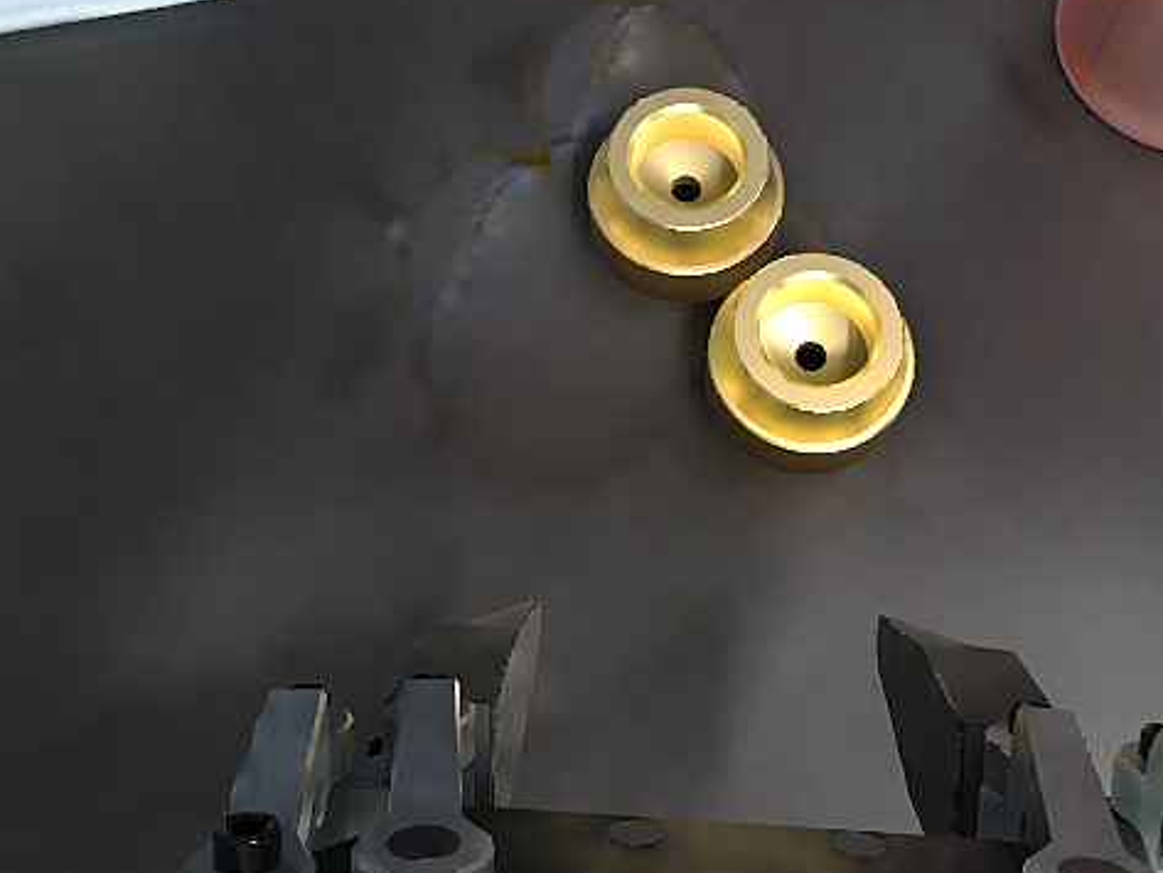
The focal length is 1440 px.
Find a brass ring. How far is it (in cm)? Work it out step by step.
Location: (844, 316)
Opposite edges: (810, 253), (810, 474)
Apparent size = 474 - 253 = 221 px
Actual size: about 4.4 cm
Depth = focal length * actual size / apparent size = 1440 * 4.4 / 221 = 28.7 cm
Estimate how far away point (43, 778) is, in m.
0.266
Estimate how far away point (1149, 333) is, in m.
0.299
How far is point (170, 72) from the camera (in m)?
0.326
